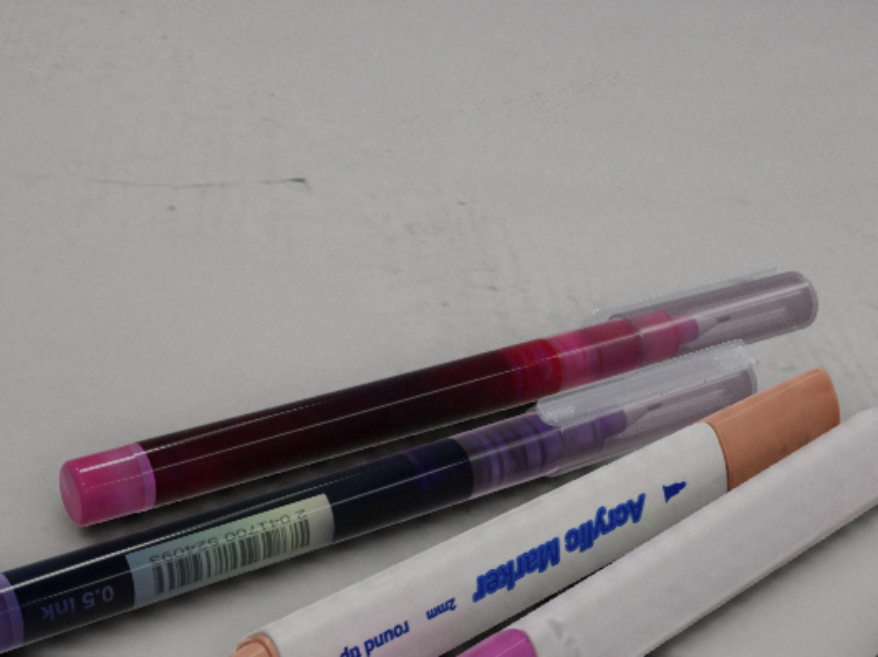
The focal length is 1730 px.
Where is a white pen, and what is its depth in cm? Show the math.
Pixel: (807, 508)
Opposite edges: (699, 510), (747, 588)
Span in the image = √((747 − 699)² + (588 − 510)²) = 92 px
Physical span ≈ 1.4 cm
Distance = focal length × physical span / span in the image = 1730 × 1.4 / 92 = 26.3 cm
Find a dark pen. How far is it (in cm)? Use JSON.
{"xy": [274, 532], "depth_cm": 24.1}
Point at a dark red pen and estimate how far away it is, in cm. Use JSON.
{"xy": [299, 437], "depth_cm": 25.9}
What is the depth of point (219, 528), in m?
0.237
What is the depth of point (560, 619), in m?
0.228
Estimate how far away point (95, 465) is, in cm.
24.4
